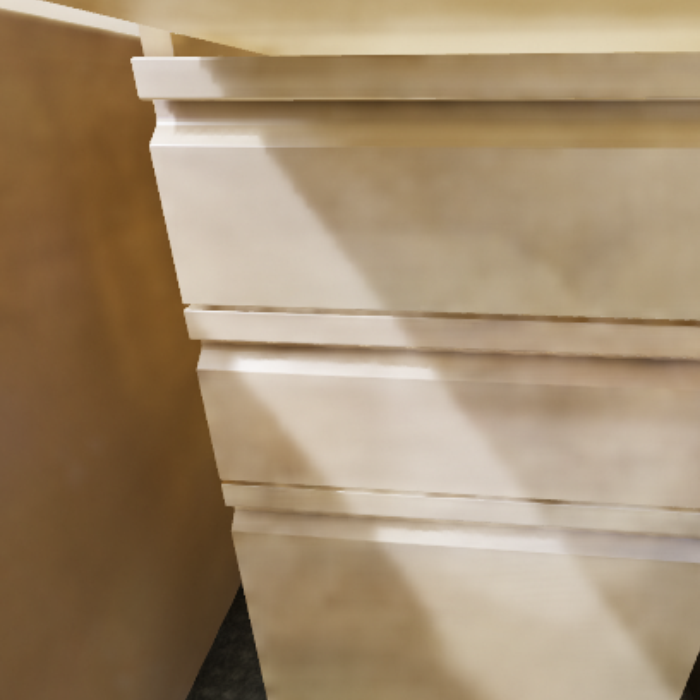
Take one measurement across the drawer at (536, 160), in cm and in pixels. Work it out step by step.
Real size ≈ 13.5 cm
Edges: (536, 53), (536, 315)
Size in pixels = 315 - 53 = 262 px
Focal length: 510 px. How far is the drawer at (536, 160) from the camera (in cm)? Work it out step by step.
Depth = focal length * real size / size in pixels = 510 * 13.5 / 262 = 26.3 cm
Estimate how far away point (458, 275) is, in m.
0.297
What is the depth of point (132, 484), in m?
0.443
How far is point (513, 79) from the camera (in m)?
0.250
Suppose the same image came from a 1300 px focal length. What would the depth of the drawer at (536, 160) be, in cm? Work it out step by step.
Depth = focal length * real size / size in pixels = 1300 * 13.5 / 262 = 67.0 cm
